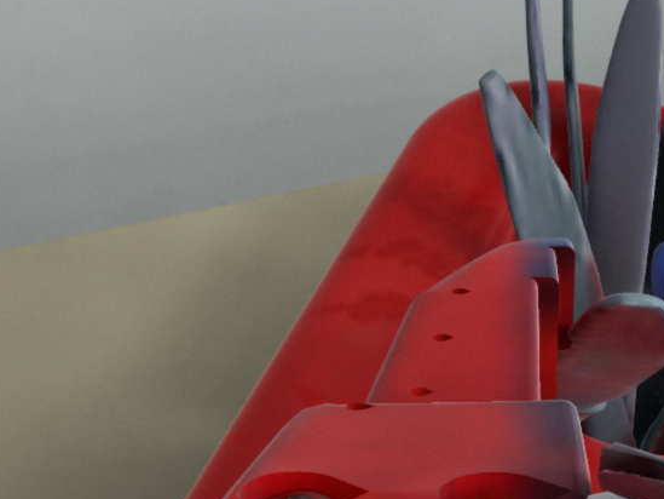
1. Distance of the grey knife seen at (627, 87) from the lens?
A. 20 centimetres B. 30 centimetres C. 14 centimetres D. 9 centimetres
A
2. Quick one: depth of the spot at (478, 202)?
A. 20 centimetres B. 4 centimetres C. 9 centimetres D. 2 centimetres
A
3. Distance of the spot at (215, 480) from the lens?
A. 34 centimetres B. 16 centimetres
B
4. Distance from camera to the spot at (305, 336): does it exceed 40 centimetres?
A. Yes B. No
B
